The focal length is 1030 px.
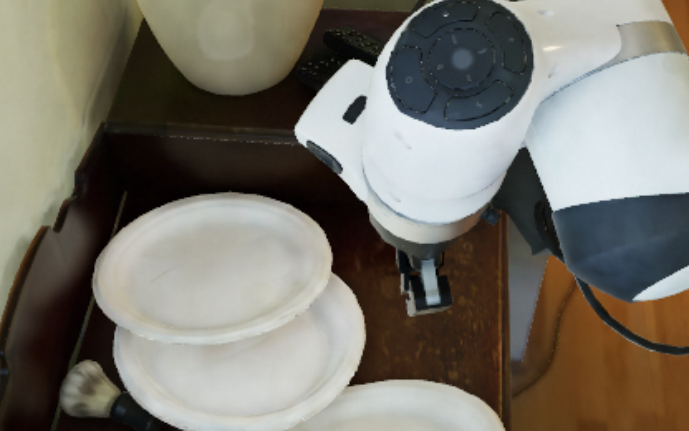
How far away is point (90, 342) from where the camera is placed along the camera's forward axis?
3.592ft

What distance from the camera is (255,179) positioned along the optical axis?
1213 millimetres

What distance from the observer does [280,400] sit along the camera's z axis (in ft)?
3.364

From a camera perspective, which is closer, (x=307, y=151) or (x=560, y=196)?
(x=560, y=196)

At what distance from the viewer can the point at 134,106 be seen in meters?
1.171

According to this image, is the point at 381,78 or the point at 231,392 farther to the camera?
the point at 231,392

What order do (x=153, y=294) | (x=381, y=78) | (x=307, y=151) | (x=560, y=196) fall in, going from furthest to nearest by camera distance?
(x=307, y=151)
(x=153, y=294)
(x=560, y=196)
(x=381, y=78)

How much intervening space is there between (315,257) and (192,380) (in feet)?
0.614

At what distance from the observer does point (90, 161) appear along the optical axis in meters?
1.121

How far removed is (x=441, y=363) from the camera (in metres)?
1.080

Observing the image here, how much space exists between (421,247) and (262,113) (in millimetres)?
514

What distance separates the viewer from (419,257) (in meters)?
0.713

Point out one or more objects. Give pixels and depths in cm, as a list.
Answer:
- shaving brush (98, 400): 100.7 cm
- white plate (245, 252): 114.2 cm

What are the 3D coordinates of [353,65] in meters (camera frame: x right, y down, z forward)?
(0.006, -0.096, 0.665)

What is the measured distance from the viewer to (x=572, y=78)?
53.4cm

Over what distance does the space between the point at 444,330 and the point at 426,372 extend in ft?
0.189

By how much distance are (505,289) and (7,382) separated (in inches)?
21.37

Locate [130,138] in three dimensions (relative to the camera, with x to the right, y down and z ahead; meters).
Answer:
(-0.247, -0.089, 1.180)
